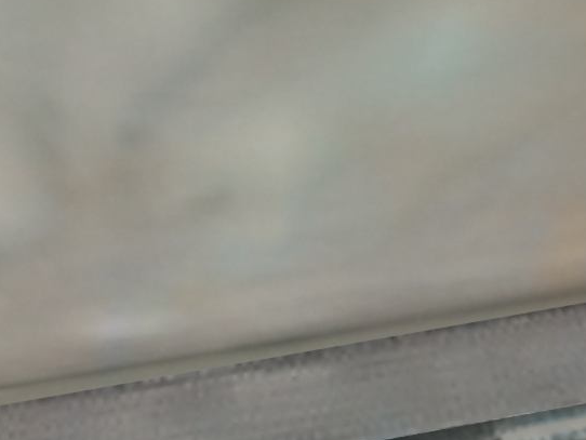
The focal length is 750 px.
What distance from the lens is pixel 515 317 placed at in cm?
9.1

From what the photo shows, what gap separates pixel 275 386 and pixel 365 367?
0.43 inches

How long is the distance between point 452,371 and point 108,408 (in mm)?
41

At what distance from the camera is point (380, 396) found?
8.8 centimetres

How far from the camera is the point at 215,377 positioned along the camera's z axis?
0.291 ft

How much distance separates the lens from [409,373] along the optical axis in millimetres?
89

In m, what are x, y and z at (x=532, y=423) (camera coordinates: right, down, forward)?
(0.031, 0.026, 0.096)

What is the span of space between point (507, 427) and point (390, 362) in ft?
0.065

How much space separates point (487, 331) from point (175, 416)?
0.126ft

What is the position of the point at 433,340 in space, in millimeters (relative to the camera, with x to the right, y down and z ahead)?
(17, 14, 90)

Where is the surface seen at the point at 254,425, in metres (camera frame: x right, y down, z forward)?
(-0.004, 0.024, 0.086)

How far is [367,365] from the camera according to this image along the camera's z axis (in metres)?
0.089

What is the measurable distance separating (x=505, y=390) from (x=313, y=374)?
0.073ft

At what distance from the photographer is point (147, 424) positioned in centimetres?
8.6

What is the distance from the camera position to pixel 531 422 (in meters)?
0.096

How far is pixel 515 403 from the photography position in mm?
87

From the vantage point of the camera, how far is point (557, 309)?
0.301 ft
